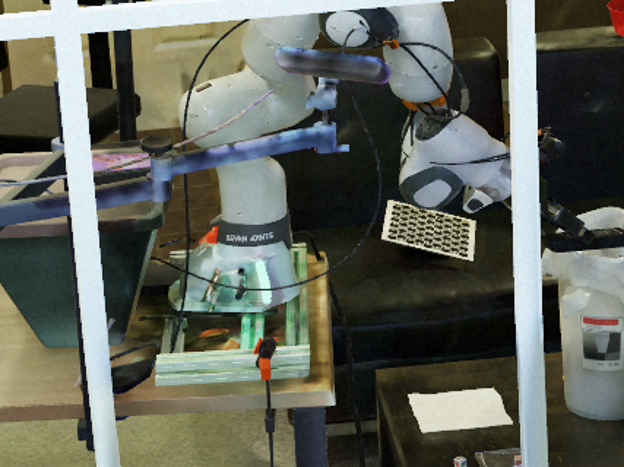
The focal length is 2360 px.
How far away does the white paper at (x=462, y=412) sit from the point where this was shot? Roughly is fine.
about 4.4 m
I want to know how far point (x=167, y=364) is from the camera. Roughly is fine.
about 3.8 m
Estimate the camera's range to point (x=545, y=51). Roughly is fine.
about 5.4 m
